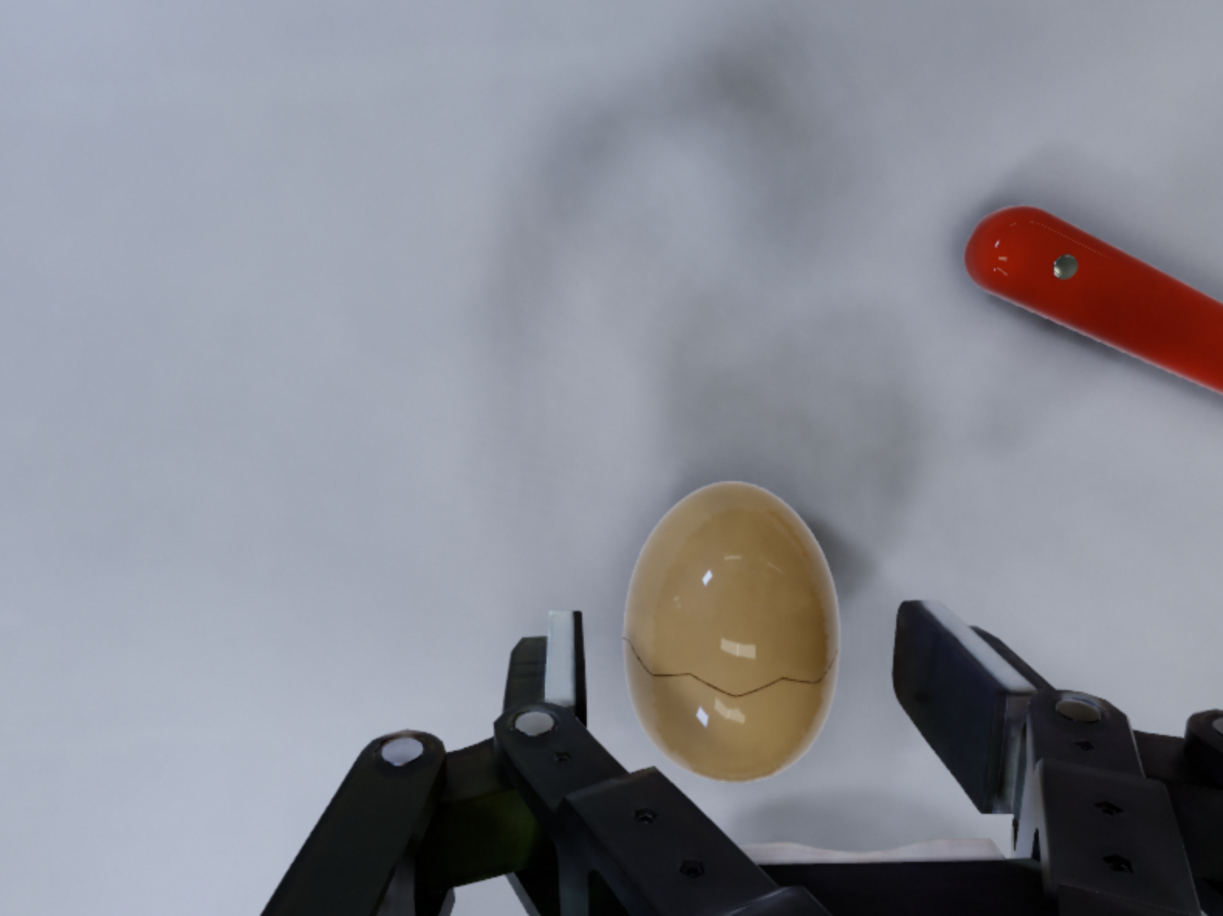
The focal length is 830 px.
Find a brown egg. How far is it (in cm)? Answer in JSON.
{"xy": [736, 590], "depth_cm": 15.3}
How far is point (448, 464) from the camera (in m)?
0.189
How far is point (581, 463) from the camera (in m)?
0.188
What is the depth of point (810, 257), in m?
0.176
